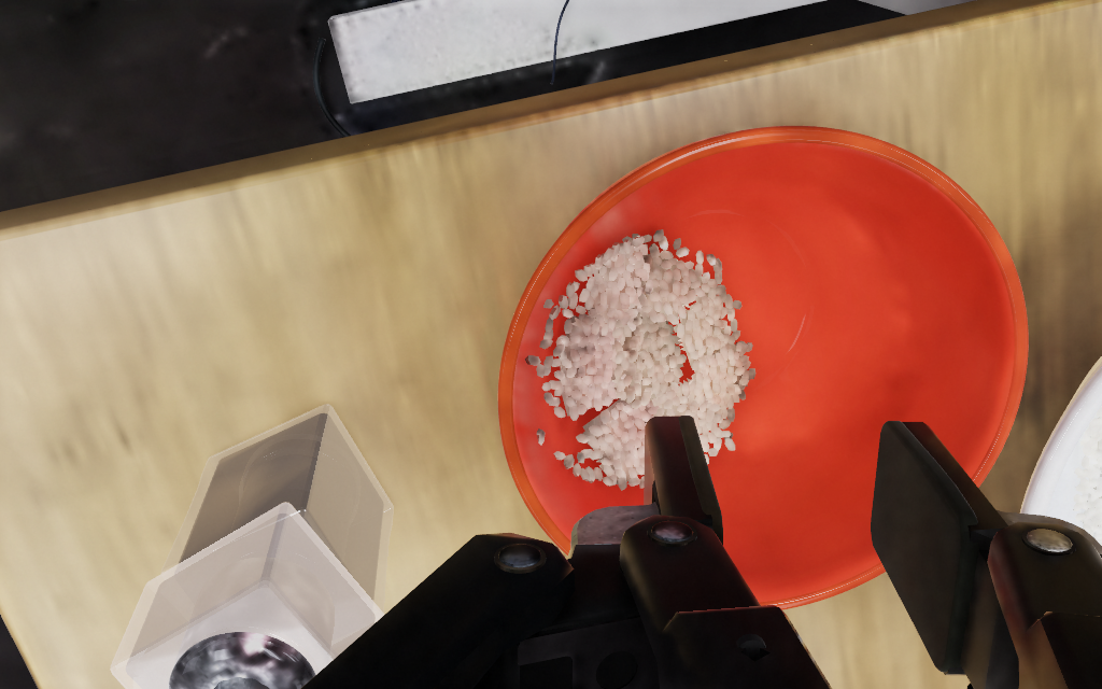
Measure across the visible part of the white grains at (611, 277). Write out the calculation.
True size ≈ 2.1 cm
Endpoints: (591, 325), (627, 240)
Size in the image = √((627 − 591)² + (325 − 240)²) = 92 px
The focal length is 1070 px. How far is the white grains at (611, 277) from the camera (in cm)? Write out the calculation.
Depth = focal length × true size / size in the image = 1070 × 2.1 / 92 = 24.4 cm
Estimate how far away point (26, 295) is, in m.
0.252
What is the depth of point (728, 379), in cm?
26.3
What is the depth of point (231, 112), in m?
1.007
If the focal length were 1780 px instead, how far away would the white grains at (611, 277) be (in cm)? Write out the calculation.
Depth = focal length × true size / size in the image = 1780 × 2.1 / 92 = 40.6 cm
